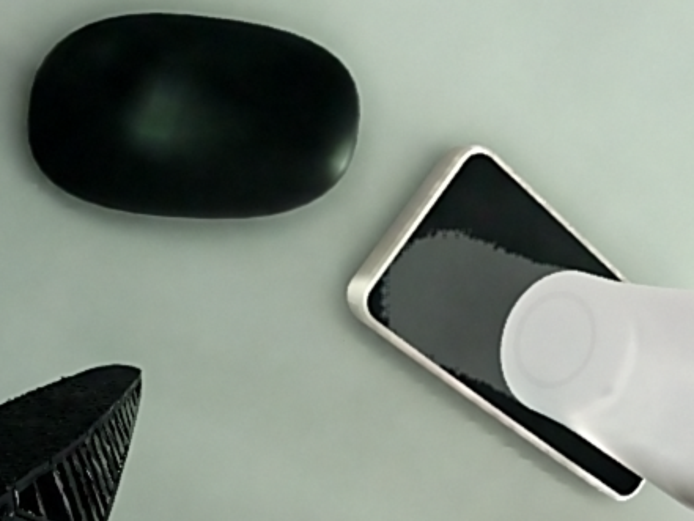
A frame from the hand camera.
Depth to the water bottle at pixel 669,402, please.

Looks like 18.8 centimetres.

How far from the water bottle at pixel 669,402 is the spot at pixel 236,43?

It's about 15.9 centimetres.

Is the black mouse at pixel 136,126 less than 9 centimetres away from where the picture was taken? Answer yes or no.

no

